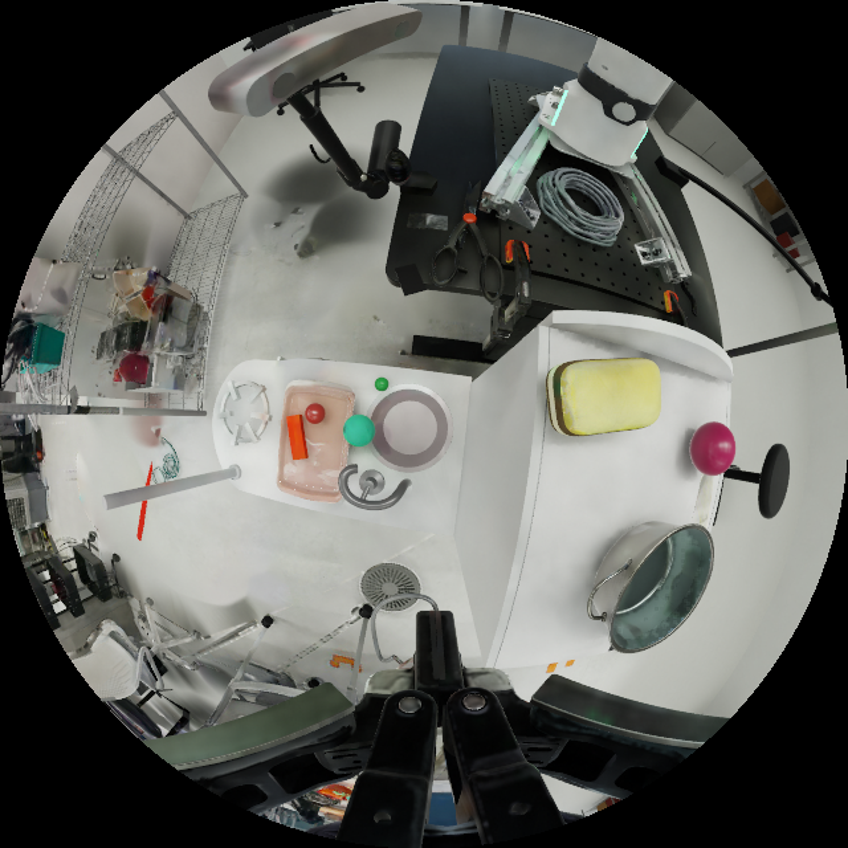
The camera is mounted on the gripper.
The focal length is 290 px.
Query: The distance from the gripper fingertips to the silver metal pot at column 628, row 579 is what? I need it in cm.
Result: 15.3cm
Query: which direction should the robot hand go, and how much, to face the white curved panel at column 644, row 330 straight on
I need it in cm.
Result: Right: 15.5cm / up: 14.1cm
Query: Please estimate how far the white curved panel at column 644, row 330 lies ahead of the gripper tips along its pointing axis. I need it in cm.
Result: 7.4cm
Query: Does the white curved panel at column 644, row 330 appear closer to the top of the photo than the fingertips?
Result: Yes
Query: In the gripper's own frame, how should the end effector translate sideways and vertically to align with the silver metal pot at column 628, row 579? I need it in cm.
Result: Right: 13.7cm / down: 3.4cm
